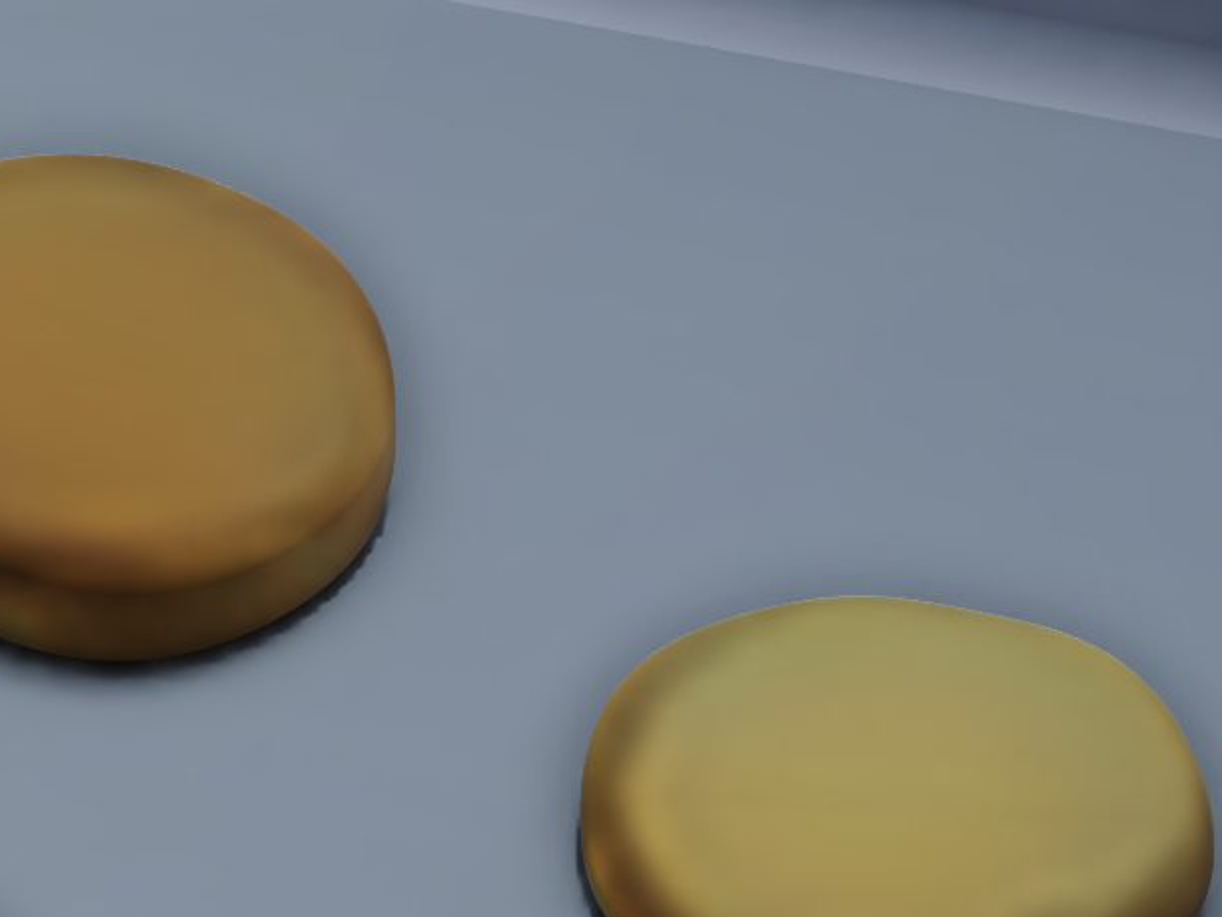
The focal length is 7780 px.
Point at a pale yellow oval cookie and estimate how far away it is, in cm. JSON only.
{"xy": [1055, 842], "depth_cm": 51.6}
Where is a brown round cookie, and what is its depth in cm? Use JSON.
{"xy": [52, 330], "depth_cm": 54.5}
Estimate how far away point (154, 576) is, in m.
0.53
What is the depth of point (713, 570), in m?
0.54
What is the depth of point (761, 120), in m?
0.58
